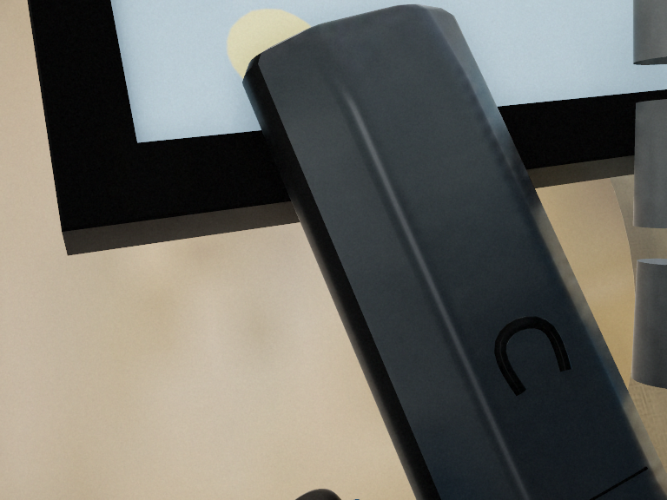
Straight-line distance, the spot at x=40, y=54 to the dark rectangular bar located at x=488, y=376: ten centimetres.
From the lens, the dark rectangular bar located at x=488, y=376 is about twelve centimetres away.
The spot at x=412, y=123 lies at a distance from the spot at x=168, y=181 of about four centimetres.
Measured from the camera, the spot at x=359, y=266 is thirteen centimetres away.
